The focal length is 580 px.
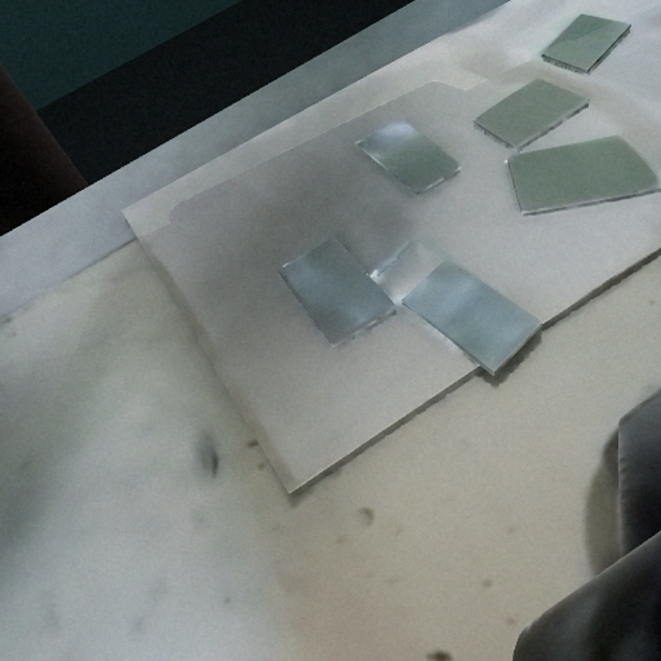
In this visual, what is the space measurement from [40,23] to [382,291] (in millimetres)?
1677

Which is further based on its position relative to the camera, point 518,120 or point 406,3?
point 406,3

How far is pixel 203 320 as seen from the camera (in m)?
0.171

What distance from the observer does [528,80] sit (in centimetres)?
20.0

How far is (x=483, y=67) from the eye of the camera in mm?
208

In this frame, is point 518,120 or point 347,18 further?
point 347,18

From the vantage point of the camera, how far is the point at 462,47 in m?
0.216

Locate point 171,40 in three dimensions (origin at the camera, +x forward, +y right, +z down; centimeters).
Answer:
(166.0, -45.3, -82.4)

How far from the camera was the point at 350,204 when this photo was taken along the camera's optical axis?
185mm

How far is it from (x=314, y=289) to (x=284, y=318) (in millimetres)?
12

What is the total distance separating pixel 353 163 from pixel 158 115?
1.449 meters

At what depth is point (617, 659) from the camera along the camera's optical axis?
0.242 feet

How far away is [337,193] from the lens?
0.188 metres

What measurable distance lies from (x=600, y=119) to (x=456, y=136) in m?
0.045

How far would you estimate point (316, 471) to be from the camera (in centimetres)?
14.1

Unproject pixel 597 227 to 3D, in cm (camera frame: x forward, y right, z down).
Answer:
(16.3, 7.5, -2.9)

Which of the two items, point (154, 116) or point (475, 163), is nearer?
point (475, 163)
